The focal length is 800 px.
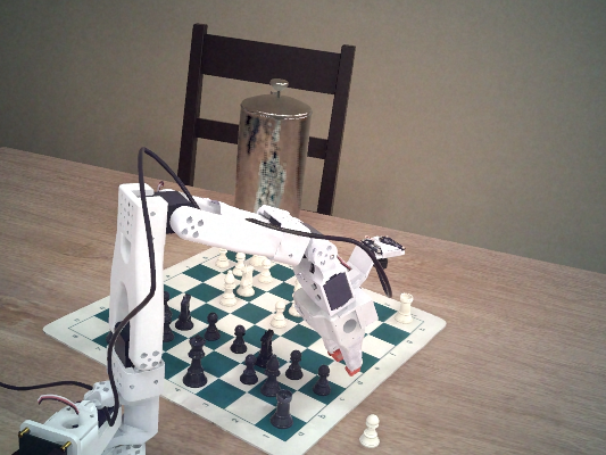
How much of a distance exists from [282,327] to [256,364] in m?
0.09

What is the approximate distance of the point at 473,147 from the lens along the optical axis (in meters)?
2.63

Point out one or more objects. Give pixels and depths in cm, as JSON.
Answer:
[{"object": "black pawn", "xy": [250, 358], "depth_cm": 84.1}, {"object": "black knight", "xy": [182, 323], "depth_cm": 93.5}, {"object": "chair", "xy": [333, 71], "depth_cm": 193.9}]

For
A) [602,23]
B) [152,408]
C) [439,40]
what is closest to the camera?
[152,408]

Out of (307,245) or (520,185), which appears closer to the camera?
(307,245)

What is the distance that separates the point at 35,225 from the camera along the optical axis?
3.817 ft

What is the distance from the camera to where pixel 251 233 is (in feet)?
2.14

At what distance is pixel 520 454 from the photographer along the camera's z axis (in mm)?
792

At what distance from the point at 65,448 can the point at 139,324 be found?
0.348 ft

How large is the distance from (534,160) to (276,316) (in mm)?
1827

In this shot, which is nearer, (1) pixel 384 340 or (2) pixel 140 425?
(2) pixel 140 425

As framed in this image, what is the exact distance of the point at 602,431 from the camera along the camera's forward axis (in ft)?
2.75

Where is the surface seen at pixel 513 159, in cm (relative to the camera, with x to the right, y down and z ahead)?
(68.6, -22.1, 260.2)

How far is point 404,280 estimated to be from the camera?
1.12 meters

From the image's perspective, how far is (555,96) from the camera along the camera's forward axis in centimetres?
248.8

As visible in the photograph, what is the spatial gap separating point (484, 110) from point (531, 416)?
1.85 meters

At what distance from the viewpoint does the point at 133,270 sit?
620mm

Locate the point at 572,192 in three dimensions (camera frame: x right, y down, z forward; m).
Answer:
(0.870, -0.112, 2.577)
